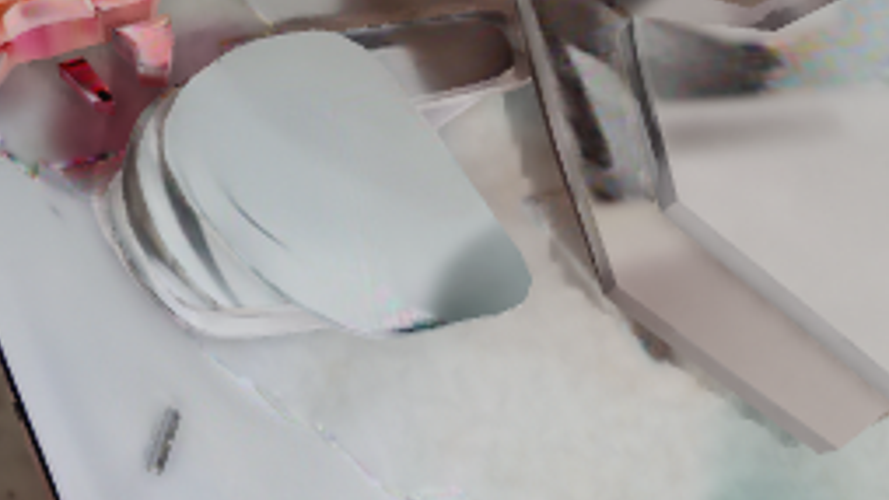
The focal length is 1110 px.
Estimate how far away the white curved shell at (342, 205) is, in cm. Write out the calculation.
Actual size ≈ 34.1 cm
Endpoints: (223, 56), (440, 327)
Size in the image = √((440 - 223)² + (327 - 56)²) = 347 px
Distance = focal length × actual size / size in the image = 1110 × 34.1 / 347 = 109.1 cm
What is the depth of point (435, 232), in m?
1.106
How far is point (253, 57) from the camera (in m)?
1.099
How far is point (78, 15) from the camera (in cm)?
108.3
